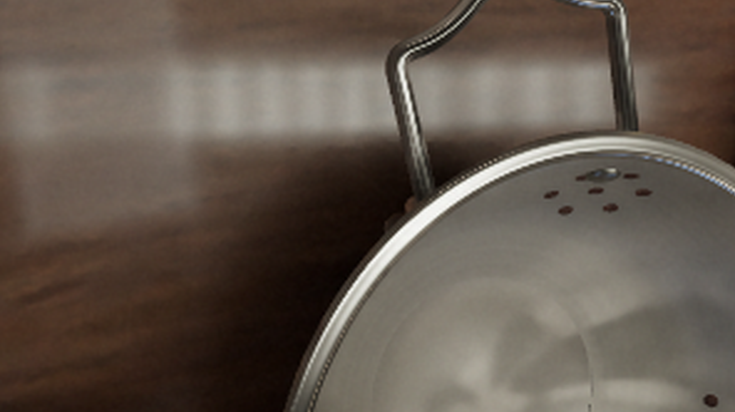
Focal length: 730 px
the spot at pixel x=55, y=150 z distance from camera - 11.0 cm.
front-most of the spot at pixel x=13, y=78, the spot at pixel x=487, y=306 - The spot at pixel x=13, y=78.
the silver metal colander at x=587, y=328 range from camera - 14.5 cm.
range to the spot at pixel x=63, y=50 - 10.9 cm.
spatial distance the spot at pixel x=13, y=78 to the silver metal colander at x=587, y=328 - 11.2 cm.
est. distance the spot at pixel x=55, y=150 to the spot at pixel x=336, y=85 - 4.8 cm.
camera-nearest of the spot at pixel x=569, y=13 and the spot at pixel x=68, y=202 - The spot at pixel x=68, y=202.
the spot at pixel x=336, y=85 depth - 12.8 cm.
